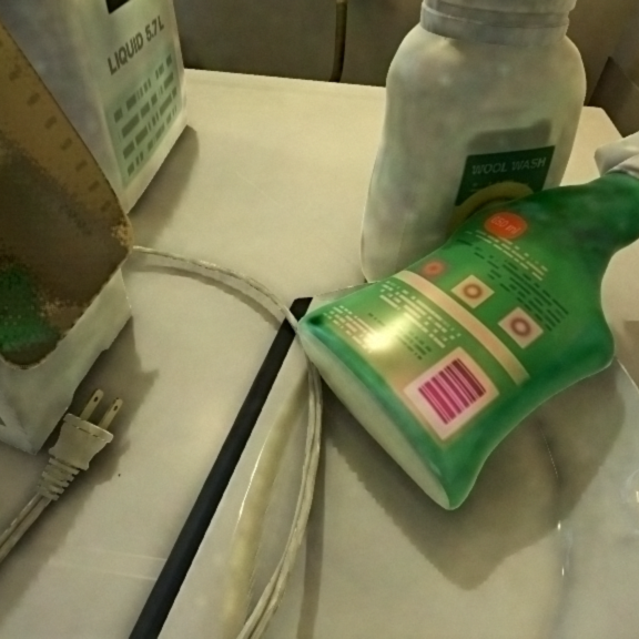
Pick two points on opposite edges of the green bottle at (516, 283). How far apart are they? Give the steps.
Physical size ≈ 19.8 cm
Edges: (363, 427), (631, 176)
Size in the image = √((631 - 363)² + (427 - 176)²) = 367 px
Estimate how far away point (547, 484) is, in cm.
25.6
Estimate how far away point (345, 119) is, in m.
0.573
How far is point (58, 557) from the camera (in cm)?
22.1
